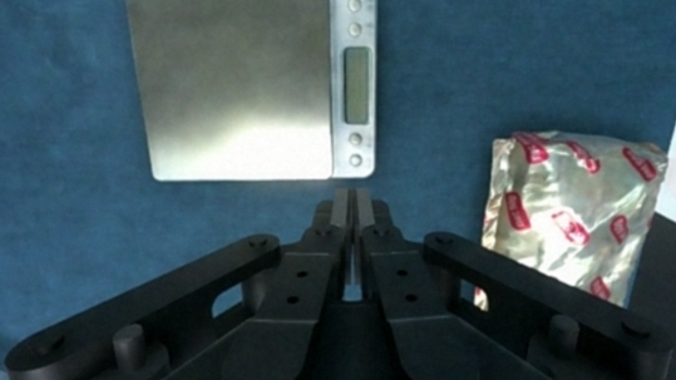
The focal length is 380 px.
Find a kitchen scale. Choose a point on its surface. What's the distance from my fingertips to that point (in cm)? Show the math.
Where the fingertips would meet: pixel (352, 217), depth ≈ 15.3 cm
Kitchen scale: pixel (294, 79), depth ≈ 19.3 cm
Forward = object depth - fingertip depth = 19.3 - 15.3 = 4.0 cm
Right of the fingertips ≈ -3.2 cm
Down from the fingertips ≈ -6.3 cm
Distance = sqrt(forward^2 + right^2 + down^2) = sqrt(4.0^2 + (-3.2)^2 + (-6.3)^2) = 8.1 cm
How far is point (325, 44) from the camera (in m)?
0.189
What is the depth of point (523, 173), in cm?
20.3
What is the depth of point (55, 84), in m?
0.205
